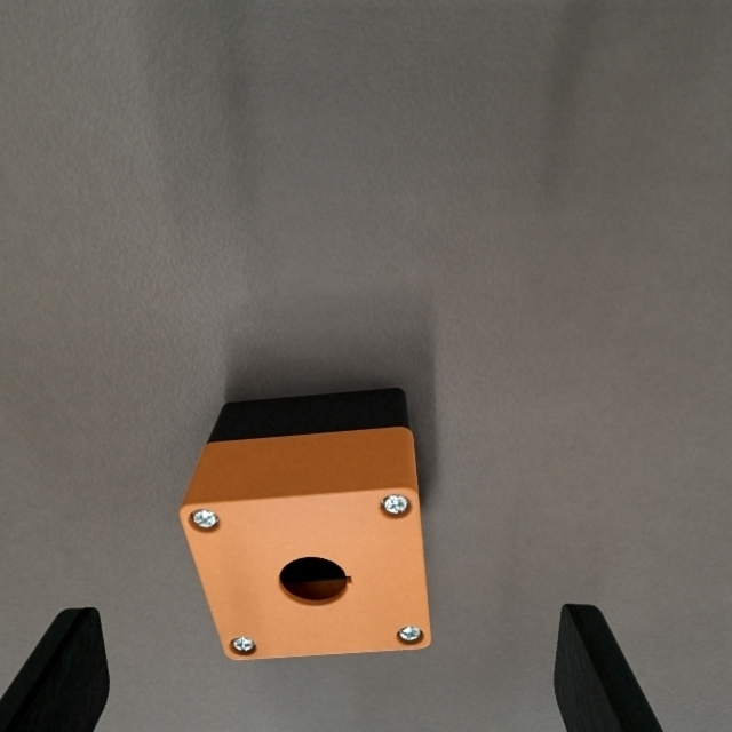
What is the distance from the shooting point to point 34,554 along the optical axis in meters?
0.29

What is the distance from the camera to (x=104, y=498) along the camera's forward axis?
0.27 meters

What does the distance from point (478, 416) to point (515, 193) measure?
0.286 ft

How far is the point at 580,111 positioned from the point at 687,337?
3.66 inches

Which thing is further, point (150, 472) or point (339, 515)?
point (150, 472)

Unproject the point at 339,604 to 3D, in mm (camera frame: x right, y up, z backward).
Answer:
(-9, -80, -213)

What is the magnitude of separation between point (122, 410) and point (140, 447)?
1.9cm

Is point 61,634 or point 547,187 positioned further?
point 547,187

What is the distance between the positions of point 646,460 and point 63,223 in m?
0.24

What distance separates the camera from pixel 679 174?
8.02 inches

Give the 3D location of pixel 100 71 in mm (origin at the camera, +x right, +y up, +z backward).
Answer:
(-80, 88, -191)

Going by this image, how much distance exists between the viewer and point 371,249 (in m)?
0.22

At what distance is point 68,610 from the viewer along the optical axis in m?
0.12

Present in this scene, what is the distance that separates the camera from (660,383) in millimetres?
242

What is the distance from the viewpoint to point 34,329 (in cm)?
23.3

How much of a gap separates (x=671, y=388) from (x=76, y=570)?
26.9cm

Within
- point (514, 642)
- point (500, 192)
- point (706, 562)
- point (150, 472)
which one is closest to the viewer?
point (500, 192)

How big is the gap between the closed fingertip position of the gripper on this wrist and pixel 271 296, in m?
0.12

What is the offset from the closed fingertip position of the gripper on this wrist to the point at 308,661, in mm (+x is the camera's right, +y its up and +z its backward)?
(-23, -102, -190)

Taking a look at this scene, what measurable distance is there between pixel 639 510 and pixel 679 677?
0.397 feet

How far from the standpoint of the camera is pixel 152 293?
0.740 ft

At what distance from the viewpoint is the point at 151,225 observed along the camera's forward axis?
21.4 centimetres

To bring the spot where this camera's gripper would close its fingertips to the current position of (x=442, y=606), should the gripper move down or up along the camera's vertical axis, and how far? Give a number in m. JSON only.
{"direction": "down", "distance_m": 0.066}

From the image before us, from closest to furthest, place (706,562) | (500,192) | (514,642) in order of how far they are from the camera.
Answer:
(500,192) < (706,562) < (514,642)

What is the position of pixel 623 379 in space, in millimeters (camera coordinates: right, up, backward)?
(98, -5, -241)

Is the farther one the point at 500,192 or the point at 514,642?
the point at 514,642

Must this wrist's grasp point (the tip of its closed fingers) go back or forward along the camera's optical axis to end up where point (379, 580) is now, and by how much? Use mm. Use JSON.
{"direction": "forward", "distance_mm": 73}
